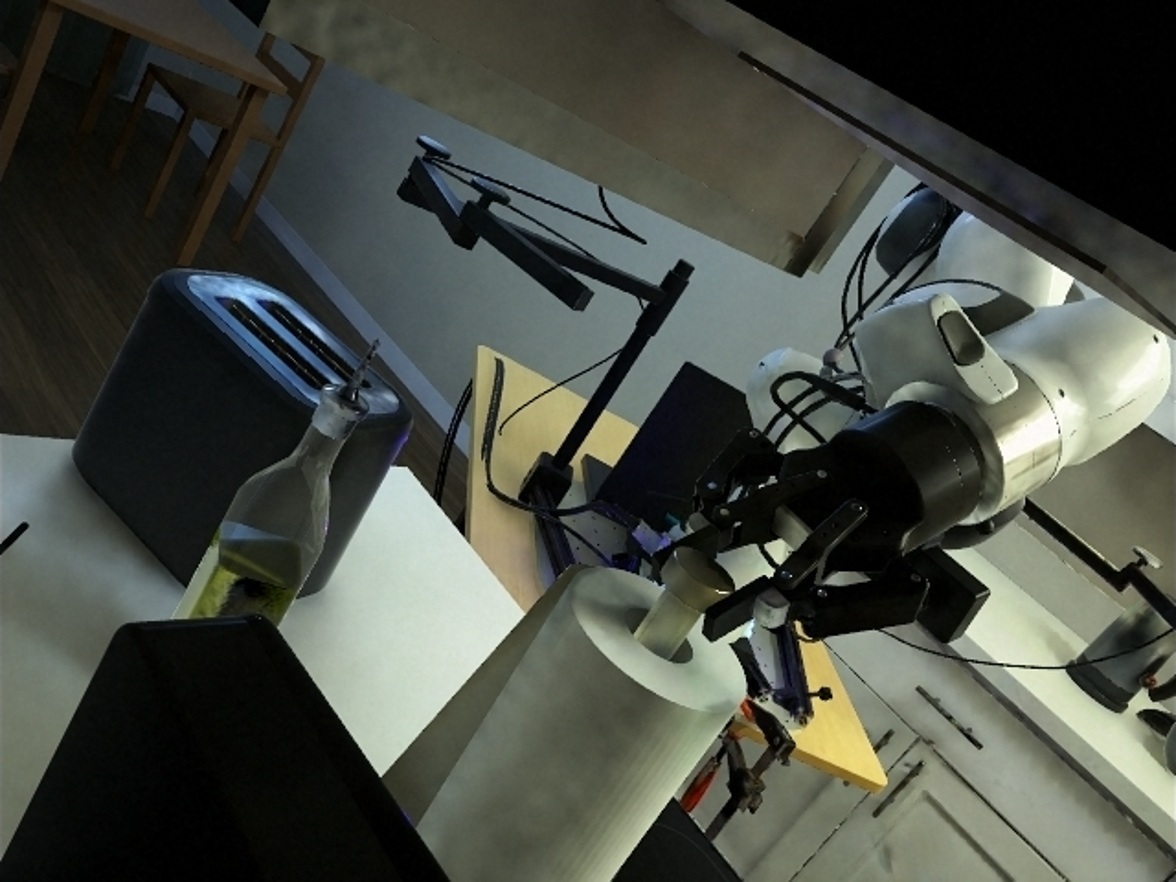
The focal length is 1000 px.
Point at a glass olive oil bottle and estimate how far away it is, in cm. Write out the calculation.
Location: (280, 554)
Opposite edges: (226, 512), (317, 560)
Size in pixels = √((317 − 226)² + (560 − 512)²) = 103 px
True size ≈ 7.0 cm
Depth = focal length × true size ÷ size in pixels = 1000 × 7.0 ÷ 103 = 68.0 cm
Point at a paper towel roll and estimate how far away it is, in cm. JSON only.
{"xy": [697, 579], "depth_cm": 47.4}
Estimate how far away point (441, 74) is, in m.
0.307
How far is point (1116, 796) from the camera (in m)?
1.683
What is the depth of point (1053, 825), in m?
1.762
